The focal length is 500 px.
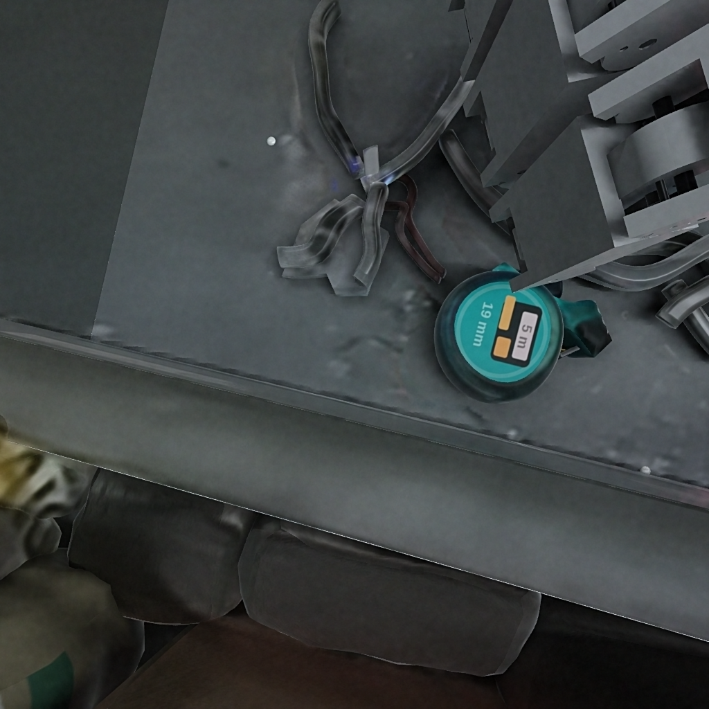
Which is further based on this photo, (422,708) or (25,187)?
(25,187)

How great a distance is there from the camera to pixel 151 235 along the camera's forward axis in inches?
12.27

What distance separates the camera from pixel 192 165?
1.015 ft

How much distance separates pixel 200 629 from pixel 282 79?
0.31 m

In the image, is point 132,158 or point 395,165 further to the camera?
point 132,158

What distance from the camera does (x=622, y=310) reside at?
0.27 meters

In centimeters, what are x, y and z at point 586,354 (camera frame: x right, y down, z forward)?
(11.7, 0.0, 25.0)

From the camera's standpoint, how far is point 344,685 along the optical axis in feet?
0.72

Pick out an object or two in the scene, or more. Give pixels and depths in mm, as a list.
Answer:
- teal tape measure [503,326]: 235 mm
- pliers [357,249]: 281 mm

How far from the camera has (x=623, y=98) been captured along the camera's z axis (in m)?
0.08

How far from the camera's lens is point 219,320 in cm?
30.2

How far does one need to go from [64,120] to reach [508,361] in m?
0.32

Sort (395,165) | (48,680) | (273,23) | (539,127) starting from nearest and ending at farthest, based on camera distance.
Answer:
(539,127) < (48,680) < (395,165) < (273,23)

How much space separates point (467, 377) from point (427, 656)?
12.1cm

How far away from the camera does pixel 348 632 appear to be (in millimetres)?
214

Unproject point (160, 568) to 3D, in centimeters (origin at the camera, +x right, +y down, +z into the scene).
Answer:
(-9.4, 10.4, 24.0)

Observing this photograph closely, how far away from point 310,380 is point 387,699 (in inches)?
6.29

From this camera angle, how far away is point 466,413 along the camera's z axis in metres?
0.28
